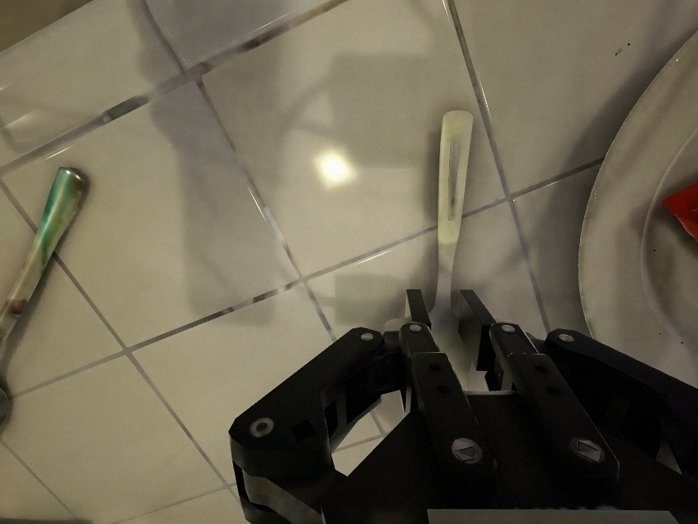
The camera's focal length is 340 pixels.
Taking depth into account, what's the distance between point (159, 142) and the metal utensil near (56, 222) (centimeters)? Return JSON.
=> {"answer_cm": 6.5}
The metal utensil near (56, 222) — depth (centimeters)? Return JSON.
=> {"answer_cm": 17.7}
farther from camera: point (83, 337) than point (569, 110)? Return JSON.
=> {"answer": true}
Give the depth of point (663, 23) relative to the camera. (in centimeters) Return JSON.
=> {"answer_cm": 13.0}
How far back from the lens is point (516, 43) (centimeters)? Return JSON.
=> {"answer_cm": 13.8}
If you measured straight from point (477, 335) to point (79, 432) with a ruler, what would you get (centimeters)? Return JSON.
=> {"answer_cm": 24.8}
